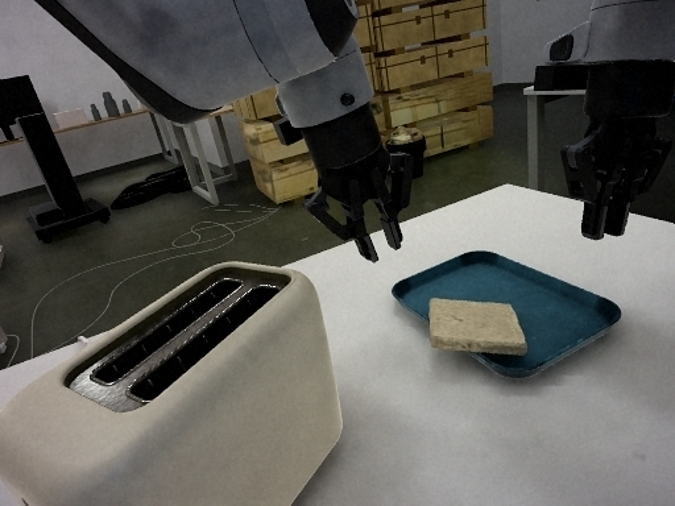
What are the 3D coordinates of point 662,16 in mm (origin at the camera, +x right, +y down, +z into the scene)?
(274, -200, 391)

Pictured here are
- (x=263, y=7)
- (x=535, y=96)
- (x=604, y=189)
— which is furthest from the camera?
(x=535, y=96)

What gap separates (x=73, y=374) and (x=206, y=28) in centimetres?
25.1

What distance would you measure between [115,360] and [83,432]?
85 millimetres

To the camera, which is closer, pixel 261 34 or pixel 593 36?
pixel 261 34

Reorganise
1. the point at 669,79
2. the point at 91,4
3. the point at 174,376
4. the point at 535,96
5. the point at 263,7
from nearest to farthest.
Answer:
1. the point at 91,4
2. the point at 263,7
3. the point at 174,376
4. the point at 669,79
5. the point at 535,96

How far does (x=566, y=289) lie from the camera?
0.553 metres

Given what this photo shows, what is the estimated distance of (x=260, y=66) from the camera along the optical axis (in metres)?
0.328

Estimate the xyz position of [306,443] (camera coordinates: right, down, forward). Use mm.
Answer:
(-24, 148, 361)

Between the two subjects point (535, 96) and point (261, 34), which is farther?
point (535, 96)

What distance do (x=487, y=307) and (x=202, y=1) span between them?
1.367 feet

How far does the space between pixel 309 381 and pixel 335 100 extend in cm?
24.5

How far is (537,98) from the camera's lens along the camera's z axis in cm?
194.9

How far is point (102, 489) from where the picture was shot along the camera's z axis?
22.8 cm

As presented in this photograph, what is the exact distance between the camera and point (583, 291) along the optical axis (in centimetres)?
53.3

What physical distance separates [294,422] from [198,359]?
0.085m

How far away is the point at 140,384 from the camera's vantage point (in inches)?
11.87

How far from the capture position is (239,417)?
0.294 metres

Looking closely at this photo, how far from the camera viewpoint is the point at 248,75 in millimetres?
334

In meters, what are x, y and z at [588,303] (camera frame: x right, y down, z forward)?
(0.286, 0.058, 0.528)

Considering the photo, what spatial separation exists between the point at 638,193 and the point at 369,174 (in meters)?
0.288

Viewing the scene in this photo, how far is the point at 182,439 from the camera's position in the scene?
0.258 m

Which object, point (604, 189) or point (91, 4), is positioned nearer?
point (91, 4)
